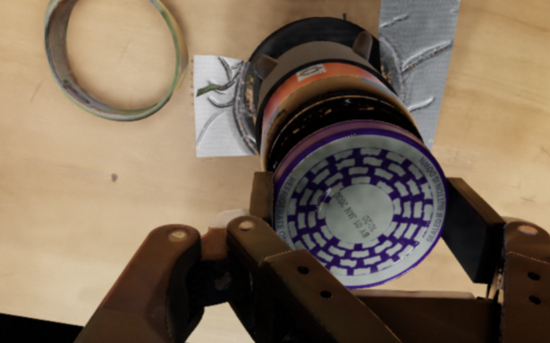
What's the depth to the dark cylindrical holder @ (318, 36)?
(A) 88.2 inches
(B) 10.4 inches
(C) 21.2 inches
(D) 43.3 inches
B
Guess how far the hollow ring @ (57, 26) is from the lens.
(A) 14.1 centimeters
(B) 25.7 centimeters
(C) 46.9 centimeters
B
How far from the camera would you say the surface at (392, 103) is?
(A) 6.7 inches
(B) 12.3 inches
A
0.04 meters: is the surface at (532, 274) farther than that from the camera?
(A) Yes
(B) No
A
